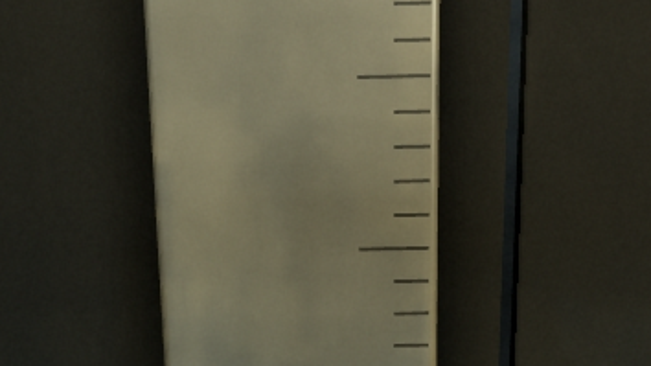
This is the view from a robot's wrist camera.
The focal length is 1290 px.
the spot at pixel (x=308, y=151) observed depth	2.8 in
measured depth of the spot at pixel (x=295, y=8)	2.7 in
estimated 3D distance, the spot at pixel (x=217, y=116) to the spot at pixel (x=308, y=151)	0.2 in
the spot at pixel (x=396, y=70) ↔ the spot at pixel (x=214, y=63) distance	0.4 in
